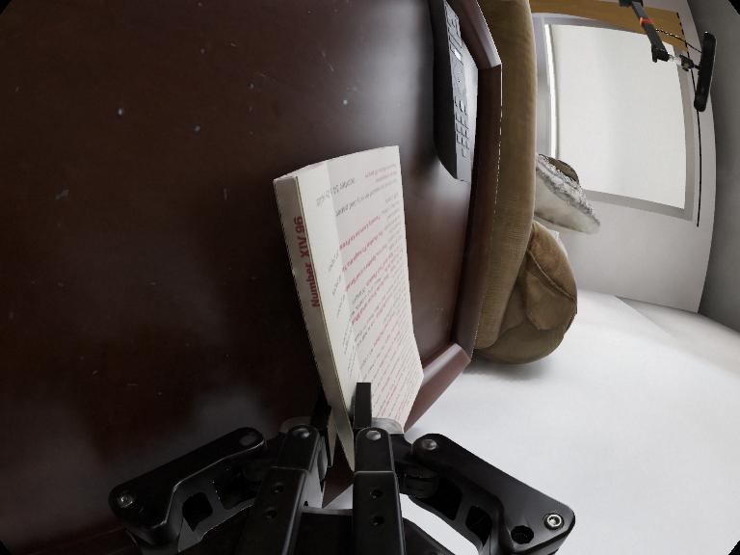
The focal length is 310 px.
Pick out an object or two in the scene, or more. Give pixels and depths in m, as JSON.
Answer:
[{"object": "remote", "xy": [444, 48], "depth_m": 0.202}, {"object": "book", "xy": [365, 278], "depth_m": 0.151}, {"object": "sofa back cushion", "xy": [547, 300], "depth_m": 0.566}]

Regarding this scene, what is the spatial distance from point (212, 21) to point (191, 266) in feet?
0.29

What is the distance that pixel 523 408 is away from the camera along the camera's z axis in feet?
1.53

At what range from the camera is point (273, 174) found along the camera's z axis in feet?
0.38

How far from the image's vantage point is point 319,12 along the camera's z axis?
111mm

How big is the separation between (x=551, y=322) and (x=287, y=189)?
0.65 m

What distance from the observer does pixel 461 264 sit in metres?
0.37

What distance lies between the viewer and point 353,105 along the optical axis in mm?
149

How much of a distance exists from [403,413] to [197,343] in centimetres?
16.1

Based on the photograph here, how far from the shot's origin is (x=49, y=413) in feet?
0.17

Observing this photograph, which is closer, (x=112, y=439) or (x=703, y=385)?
(x=112, y=439)

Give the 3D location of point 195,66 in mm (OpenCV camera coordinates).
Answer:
(-58, -70, 76)

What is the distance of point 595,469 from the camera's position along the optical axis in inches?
11.28

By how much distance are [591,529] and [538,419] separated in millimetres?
241

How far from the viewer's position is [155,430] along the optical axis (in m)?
0.09

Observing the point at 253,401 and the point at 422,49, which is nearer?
the point at 253,401

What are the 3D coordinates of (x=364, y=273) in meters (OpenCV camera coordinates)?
(-0.003, -0.002, 0.149)
